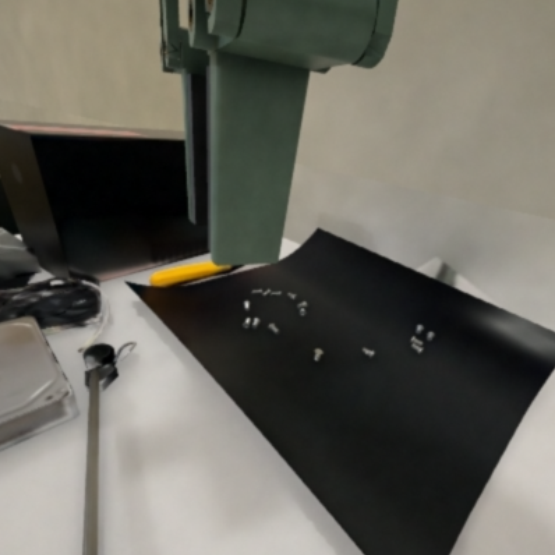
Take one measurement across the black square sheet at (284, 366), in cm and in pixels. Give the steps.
Real size: about 32.3 cm
Edge pixels: (127, 281), (490, 477)
Size in the image = sqrt((490 - 127)^2 + (477 - 281)^2) = 413 px
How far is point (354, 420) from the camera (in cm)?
21.5
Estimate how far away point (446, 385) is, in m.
0.26
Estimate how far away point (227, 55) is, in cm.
6.7
